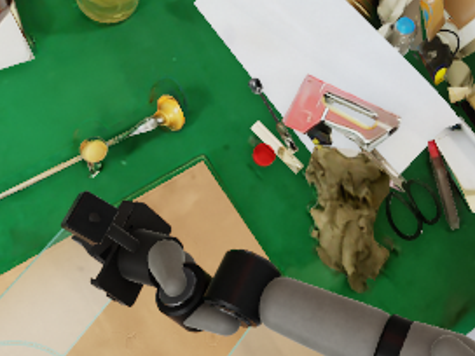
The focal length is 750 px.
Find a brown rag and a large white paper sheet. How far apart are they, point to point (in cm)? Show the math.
Brown rag: pixel (343, 177), depth ≈ 102.0 cm
Large white paper sheet: pixel (248, 2), depth ≈ 109.6 cm
Difference across the image ≈ 28.1 cm
Depth difference = 109.6 − 102.0 = 7.6 cm
Straight-line distance = √(difference across the image² + depth difference²) = √(28.1² + 7.6²) = 29.1 cm
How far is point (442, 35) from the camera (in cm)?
115.8
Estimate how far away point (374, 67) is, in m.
1.082
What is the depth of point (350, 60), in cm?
109.4
